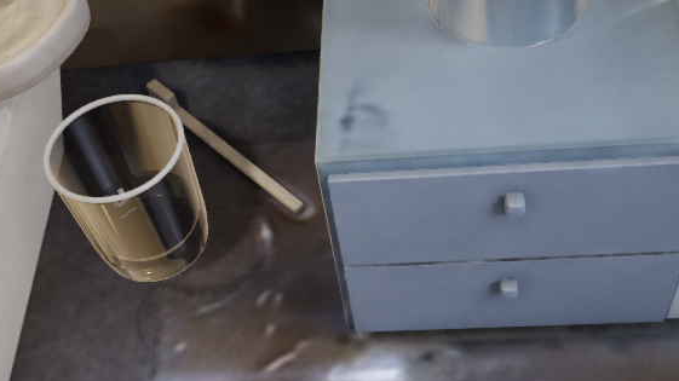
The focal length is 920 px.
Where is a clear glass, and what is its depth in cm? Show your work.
Position in the image: (131, 207)
Edge pixels: (84, 106), (191, 263)
Apparent span = √((191 - 84)² + (263 - 106)²) = 190 px
Real span ≈ 10.4 cm
Distance from the camera = focal length × real span / apparent span = 920 × 10.4 / 190 = 50.4 cm
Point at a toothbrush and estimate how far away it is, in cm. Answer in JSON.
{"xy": [189, 120], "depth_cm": 59.6}
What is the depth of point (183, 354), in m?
0.502
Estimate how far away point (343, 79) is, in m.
0.410
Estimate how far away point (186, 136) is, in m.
0.596
